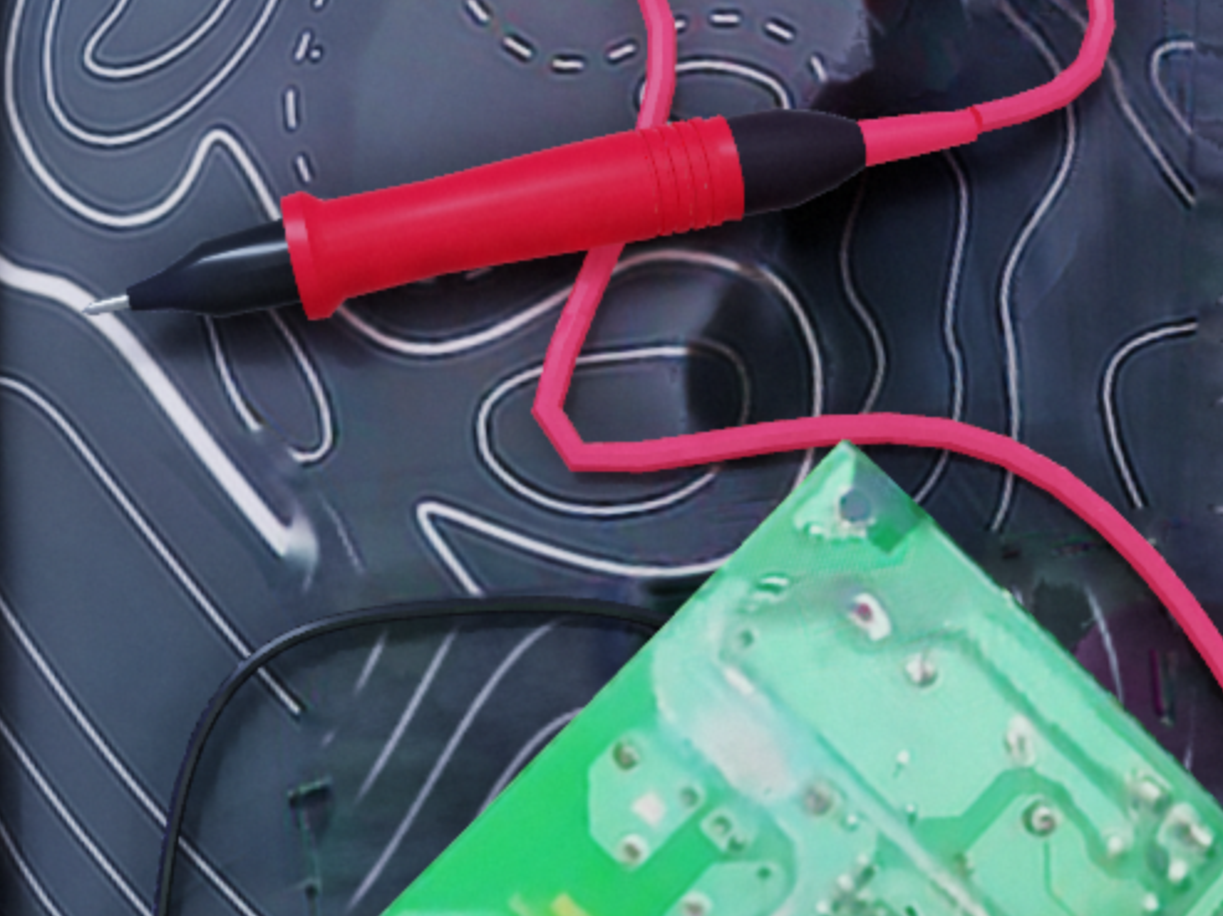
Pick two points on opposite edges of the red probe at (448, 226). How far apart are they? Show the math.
Actual size ≈ 13.2 cm
Edges: (126, 291), (974, 122)
Size in pixels = sqrt((974 - 126)^2 + (291 - 122)^2) = 865 px
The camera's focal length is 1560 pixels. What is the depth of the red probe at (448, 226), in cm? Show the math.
Distance from the camera = focal length * actual size / size in pixels = 1560 * 13.2 / 865 = 23.8 cm
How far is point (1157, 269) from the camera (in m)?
0.238
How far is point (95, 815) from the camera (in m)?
0.228
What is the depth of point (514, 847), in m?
0.183
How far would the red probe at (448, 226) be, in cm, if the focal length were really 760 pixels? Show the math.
Distance from the camera = focal length * actual size / size in pixels = 760 * 13.2 / 865 = 11.6 cm
